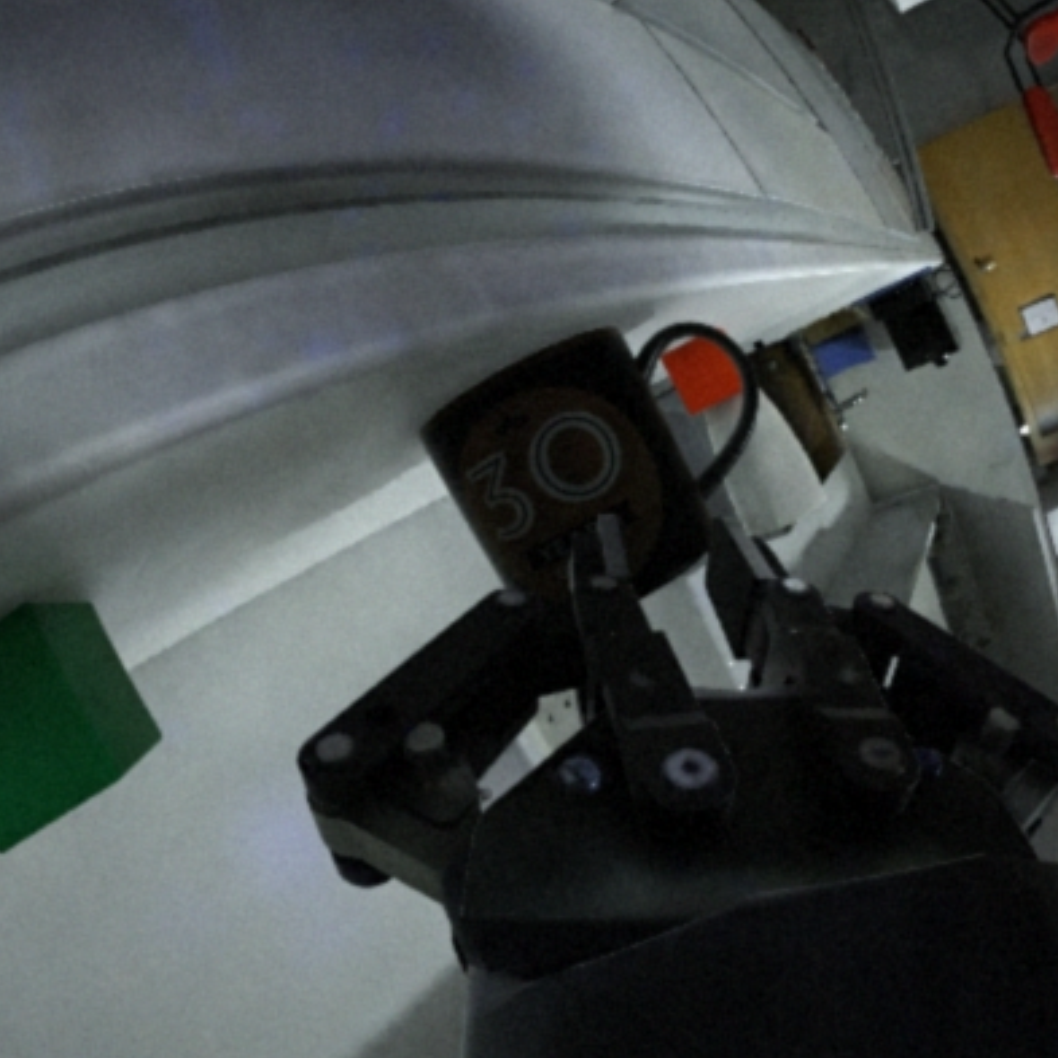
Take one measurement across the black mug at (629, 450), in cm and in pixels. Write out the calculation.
True span ≈ 12.3 cm
Edges: (474, 537), (755, 381)
Apparent span = √((755 - 474)² + (537 - 381)²) = 321 px
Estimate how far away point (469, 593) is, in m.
0.82
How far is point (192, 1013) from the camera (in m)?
0.44
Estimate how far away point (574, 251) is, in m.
0.18
